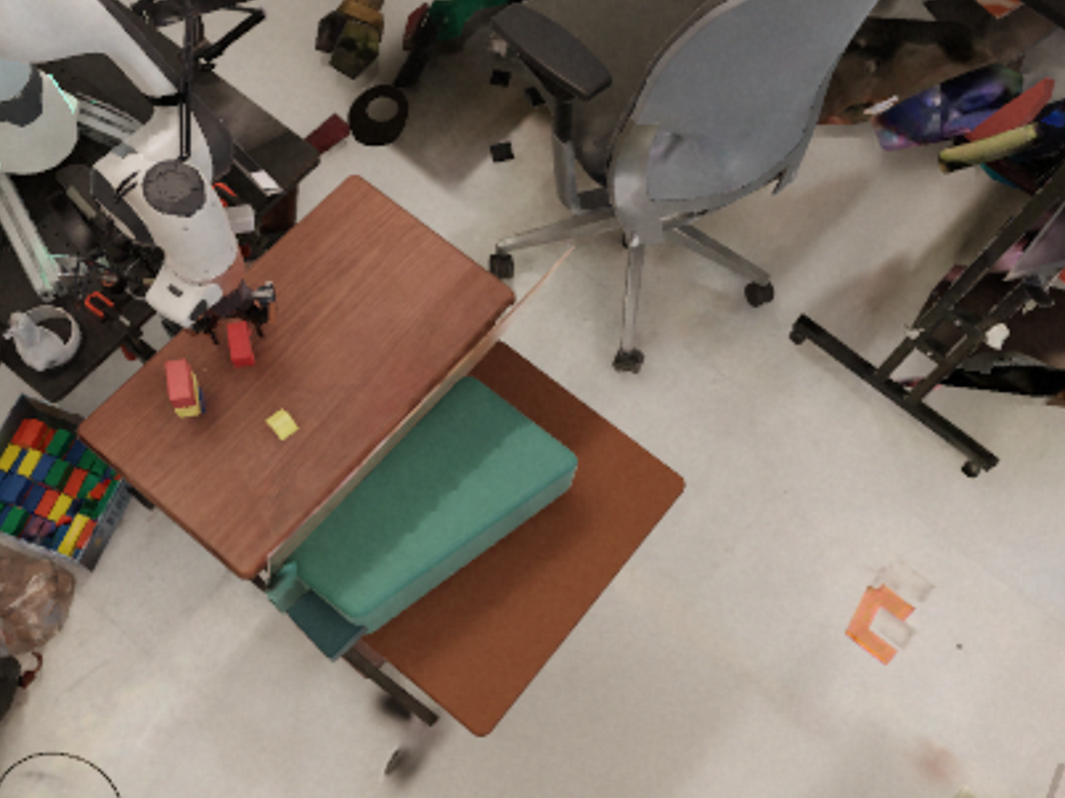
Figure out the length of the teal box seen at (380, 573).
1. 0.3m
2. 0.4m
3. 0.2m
2
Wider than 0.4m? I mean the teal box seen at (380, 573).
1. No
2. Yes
1
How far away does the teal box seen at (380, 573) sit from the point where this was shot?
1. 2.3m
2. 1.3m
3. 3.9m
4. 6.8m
2
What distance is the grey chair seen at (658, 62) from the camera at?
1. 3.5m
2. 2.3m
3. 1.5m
3
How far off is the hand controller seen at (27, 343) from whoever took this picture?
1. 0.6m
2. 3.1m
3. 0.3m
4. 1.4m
4
